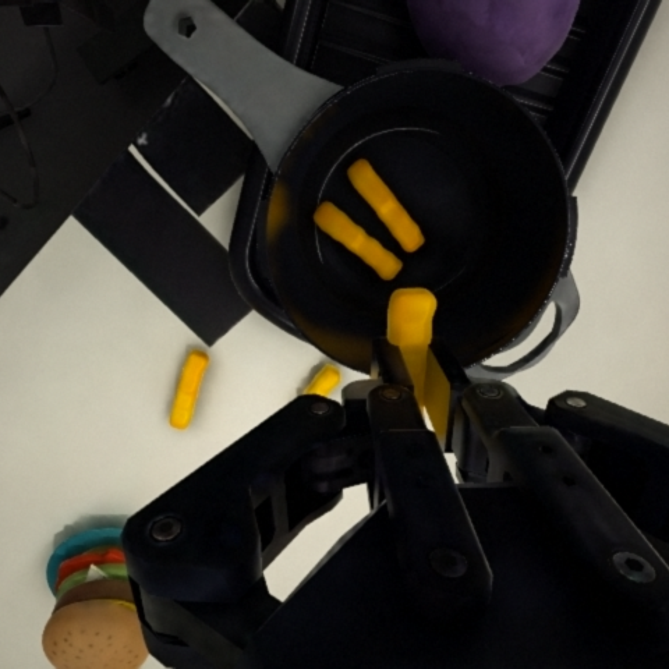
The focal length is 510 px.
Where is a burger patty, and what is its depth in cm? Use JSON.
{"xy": [116, 590], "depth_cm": 32.6}
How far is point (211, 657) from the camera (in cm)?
8.2
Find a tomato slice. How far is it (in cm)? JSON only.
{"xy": [64, 567], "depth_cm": 34.3}
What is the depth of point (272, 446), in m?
0.107
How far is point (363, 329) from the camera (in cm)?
25.2
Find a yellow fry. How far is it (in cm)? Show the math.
Location: (343, 232)
Opposite edges: (318, 209), (397, 273)
Apparent size = sqrt((397 - 318)^2 + (273 - 209)^2) = 102 px
Real size: about 5.3 cm
Distance from the camera = focal length * real size / apparent size = 510 * 5.3 / 102 = 26.5 cm
